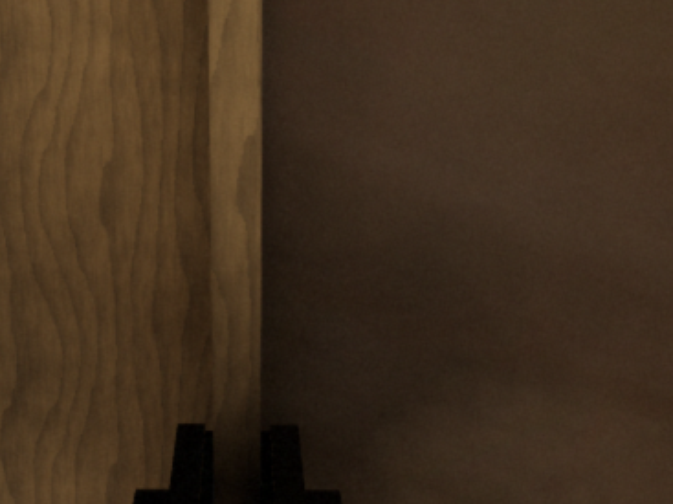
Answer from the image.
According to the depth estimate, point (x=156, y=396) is 21.0 cm from the camera.
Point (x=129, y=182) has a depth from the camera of 19.5 cm.
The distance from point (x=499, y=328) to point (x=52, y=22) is 11.0 cm.
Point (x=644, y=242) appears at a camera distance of 22.2 cm.
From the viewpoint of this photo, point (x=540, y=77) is 20.9 cm away.
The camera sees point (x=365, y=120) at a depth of 20.8 cm.
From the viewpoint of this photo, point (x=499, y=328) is 22.5 cm away.
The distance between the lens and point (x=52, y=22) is 18.5 cm.
